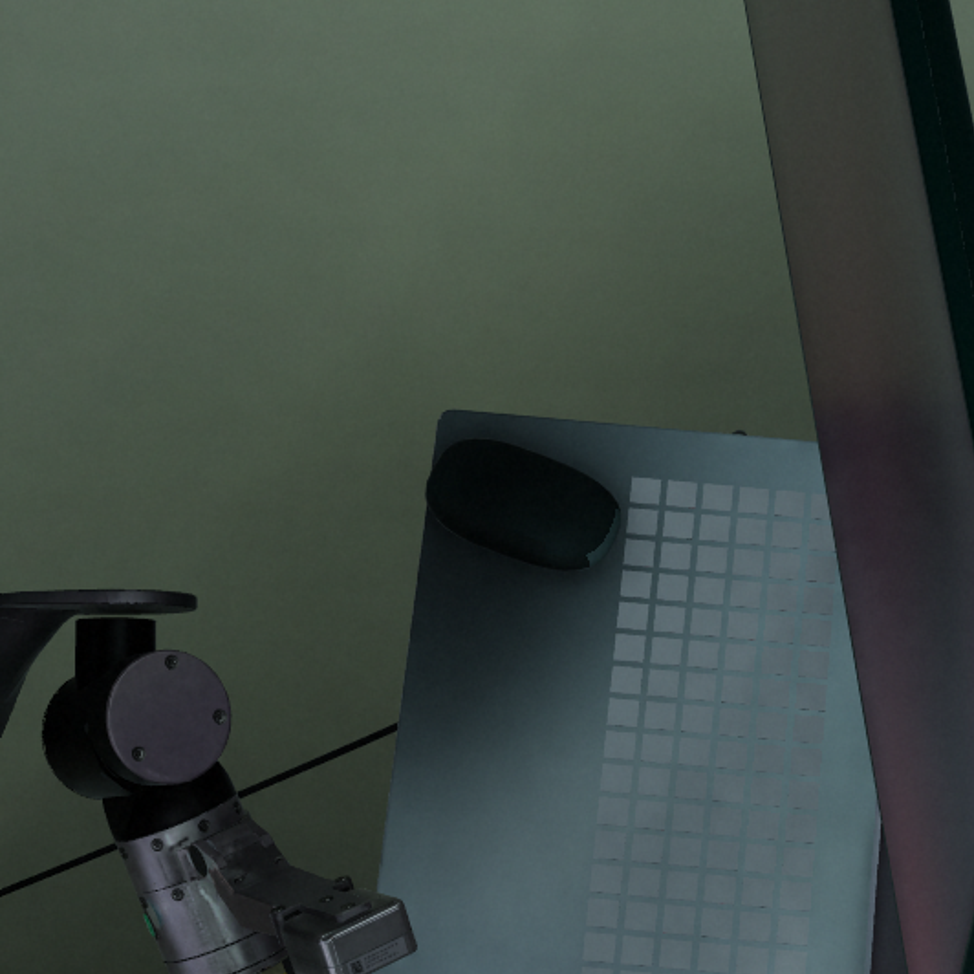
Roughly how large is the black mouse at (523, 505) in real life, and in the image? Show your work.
True size ≈ 10.0 cm
Edges: (432, 469), (614, 542)
Size in pixels = √((614 - 432)² + (542 - 469)²) = 196 px
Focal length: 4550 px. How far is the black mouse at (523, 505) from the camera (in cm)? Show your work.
Depth = focal length · true size / size in pixels = 4550 · 10.0 / 196 = 232.1 cm
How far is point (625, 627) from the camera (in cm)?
228.4
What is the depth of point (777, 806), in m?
2.236
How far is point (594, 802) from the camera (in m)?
2.233
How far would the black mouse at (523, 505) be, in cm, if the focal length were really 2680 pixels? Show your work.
Depth = focal length · true size / size in pixels = 2680 · 10.0 / 196 = 136.7 cm
